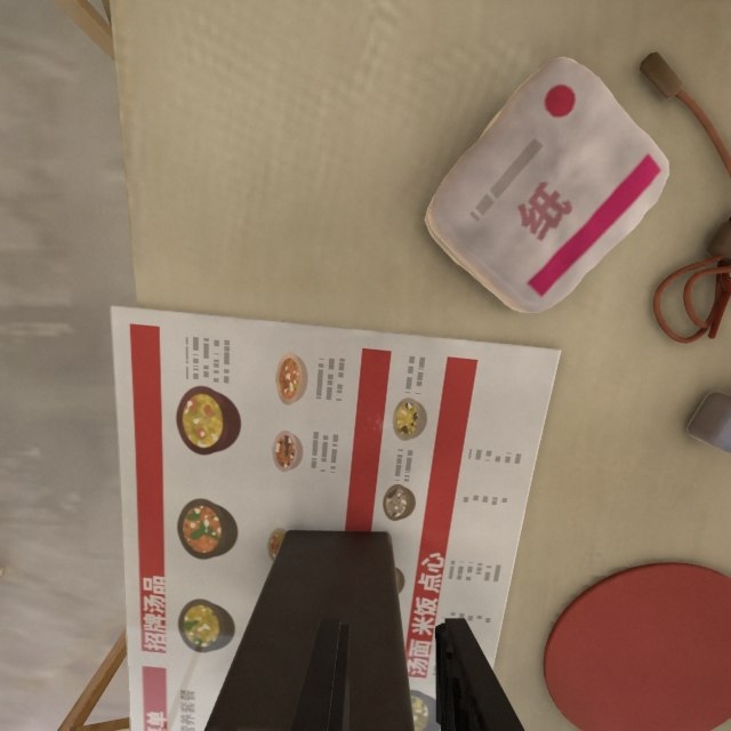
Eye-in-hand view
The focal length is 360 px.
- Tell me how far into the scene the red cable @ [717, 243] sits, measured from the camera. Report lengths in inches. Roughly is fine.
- About 9 in.
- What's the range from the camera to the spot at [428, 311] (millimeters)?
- Looks like 242 mm.
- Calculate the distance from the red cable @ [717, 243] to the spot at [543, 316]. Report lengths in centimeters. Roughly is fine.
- Close to 11 cm.
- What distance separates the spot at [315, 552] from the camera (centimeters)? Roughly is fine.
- Maybe 25 cm.
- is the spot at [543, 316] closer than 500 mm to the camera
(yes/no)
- Yes.
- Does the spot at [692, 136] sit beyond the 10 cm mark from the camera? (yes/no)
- Yes.
